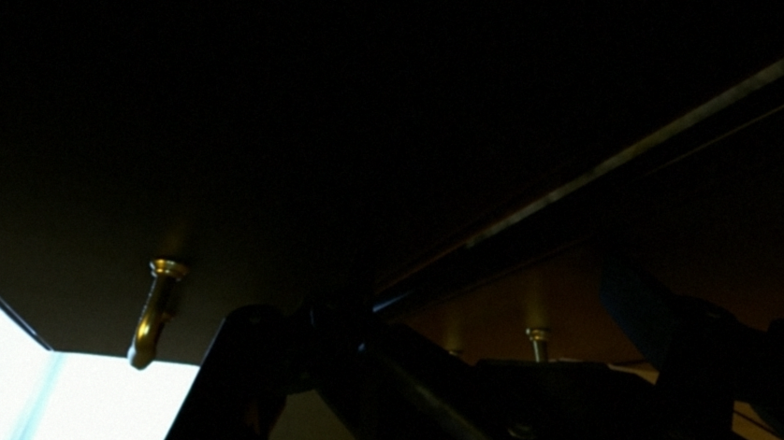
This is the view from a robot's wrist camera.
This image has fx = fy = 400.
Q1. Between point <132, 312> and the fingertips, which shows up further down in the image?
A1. Point <132, 312>

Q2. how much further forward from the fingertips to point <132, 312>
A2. 6.5 cm

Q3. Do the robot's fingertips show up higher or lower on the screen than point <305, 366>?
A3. Higher

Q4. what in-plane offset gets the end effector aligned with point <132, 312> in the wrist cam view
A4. 20.0 cm left and 7.0 cm down

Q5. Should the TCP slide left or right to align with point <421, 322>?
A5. Left

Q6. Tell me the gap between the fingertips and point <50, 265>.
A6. 19.3 cm

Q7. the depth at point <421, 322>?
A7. 25.0 cm

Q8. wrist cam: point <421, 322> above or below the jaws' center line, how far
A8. 7.8 cm down

